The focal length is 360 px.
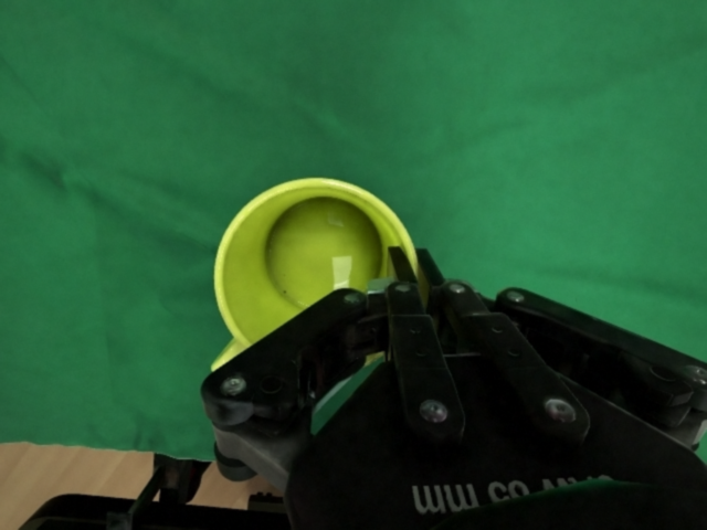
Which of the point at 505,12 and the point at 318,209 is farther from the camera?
the point at 505,12

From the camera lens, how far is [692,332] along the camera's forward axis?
0.296m

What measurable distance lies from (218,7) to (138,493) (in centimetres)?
137.2

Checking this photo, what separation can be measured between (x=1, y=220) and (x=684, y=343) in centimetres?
53.7

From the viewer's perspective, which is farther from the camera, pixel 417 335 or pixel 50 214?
pixel 50 214

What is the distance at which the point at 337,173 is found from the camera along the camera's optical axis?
0.870 feet

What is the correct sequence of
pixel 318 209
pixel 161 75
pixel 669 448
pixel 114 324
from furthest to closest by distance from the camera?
1. pixel 114 324
2. pixel 161 75
3. pixel 318 209
4. pixel 669 448

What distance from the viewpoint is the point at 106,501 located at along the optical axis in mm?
305

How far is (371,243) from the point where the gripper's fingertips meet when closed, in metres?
0.068

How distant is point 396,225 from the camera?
14.9 centimetres

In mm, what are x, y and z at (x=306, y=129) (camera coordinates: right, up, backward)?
(-34, 97, -260)

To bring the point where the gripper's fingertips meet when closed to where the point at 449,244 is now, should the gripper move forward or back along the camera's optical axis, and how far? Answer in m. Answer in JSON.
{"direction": "forward", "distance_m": 0.108}

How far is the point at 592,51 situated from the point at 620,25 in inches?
0.97

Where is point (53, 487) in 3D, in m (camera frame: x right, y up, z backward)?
(-0.918, -0.682, -1.112)

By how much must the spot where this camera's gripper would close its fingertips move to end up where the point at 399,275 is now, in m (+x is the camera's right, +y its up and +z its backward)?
(-0.007, -0.003, 0.032)

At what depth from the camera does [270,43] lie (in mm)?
249

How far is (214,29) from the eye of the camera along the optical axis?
0.245 m

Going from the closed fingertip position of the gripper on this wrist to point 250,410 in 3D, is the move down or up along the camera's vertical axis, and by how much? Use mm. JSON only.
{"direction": "down", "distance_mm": 32}

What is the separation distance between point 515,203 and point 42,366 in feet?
1.265

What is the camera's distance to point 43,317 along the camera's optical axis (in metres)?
0.275

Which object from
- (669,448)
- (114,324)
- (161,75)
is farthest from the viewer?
(114,324)

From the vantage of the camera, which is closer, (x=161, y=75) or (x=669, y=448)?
(x=669, y=448)

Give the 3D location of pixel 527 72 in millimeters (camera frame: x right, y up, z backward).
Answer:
(125, 138, -260)

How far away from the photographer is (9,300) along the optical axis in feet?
0.897

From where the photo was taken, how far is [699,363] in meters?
0.092

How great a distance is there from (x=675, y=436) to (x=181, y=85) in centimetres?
30.6
